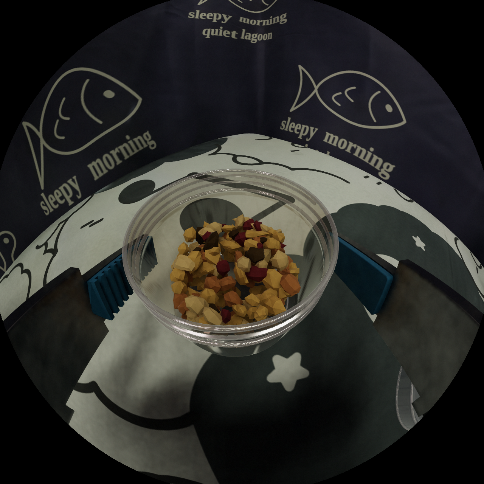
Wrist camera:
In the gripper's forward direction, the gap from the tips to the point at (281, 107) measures 31.8cm.
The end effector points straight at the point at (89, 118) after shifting 22.0cm left and 15.6cm up.
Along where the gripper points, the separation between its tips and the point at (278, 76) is 29.3cm.
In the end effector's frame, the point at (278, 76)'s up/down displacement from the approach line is 29.8cm up.
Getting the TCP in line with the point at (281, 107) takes 9.9cm right and 22.1cm up.
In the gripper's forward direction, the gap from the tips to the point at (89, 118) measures 11.2cm.
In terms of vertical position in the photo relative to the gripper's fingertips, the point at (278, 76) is further up.
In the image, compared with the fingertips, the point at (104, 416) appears lower.
